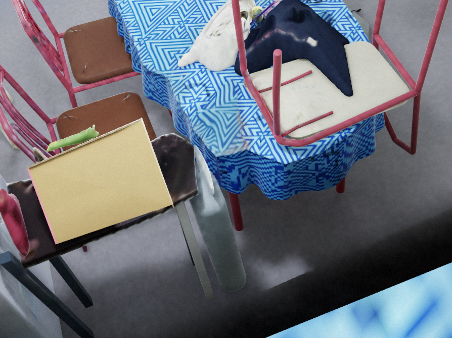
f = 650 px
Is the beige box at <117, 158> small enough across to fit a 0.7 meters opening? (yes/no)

Yes

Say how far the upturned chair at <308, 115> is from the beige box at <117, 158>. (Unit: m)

0.66

